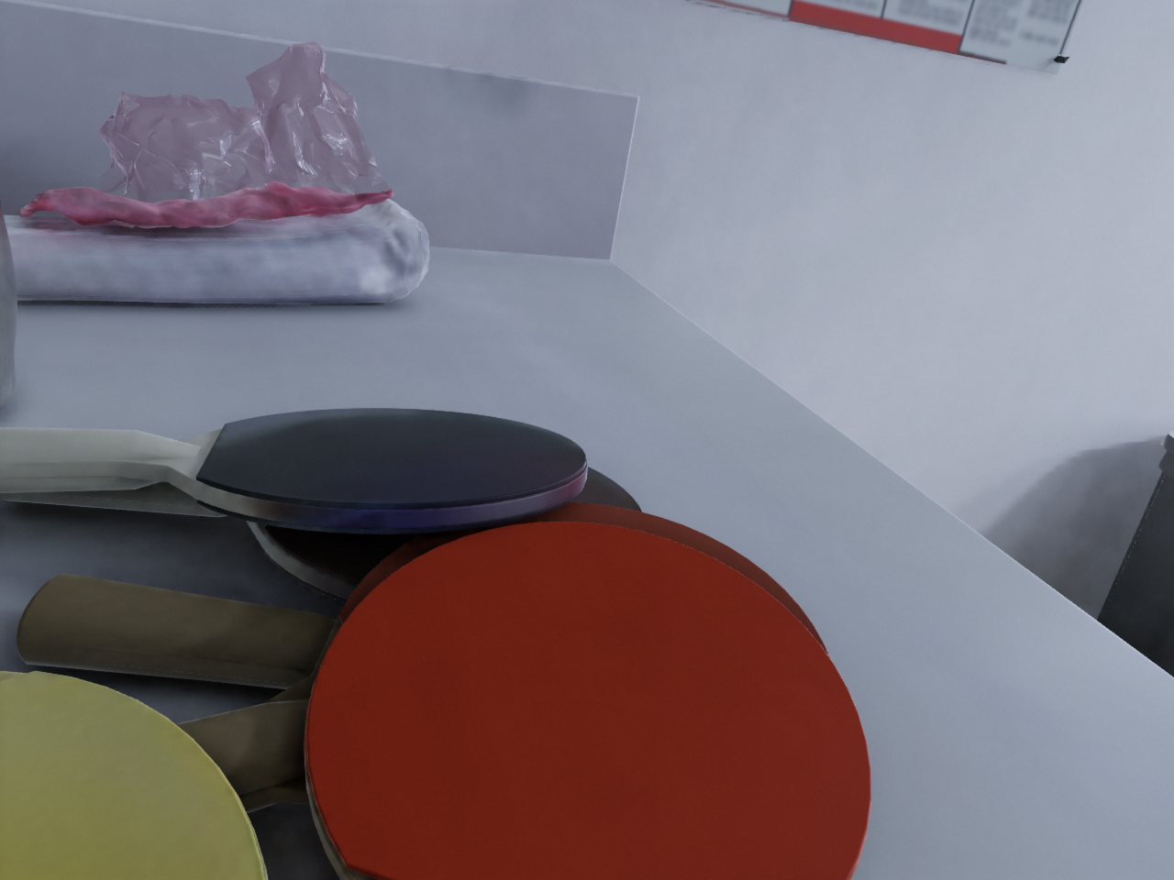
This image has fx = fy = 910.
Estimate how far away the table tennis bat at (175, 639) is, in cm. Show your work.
Physical span ≈ 2.7 cm
Opposite edges: (172, 677), (180, 591)
Apparent span = √((180 − 172)² + (677 − 591)²) = 86 px
Distance = focal length × physical span ÷ apparent span = 910 × 2.7 ÷ 86 = 28.6 cm
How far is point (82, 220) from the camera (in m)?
0.542
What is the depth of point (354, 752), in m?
0.219
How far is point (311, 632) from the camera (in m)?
0.280
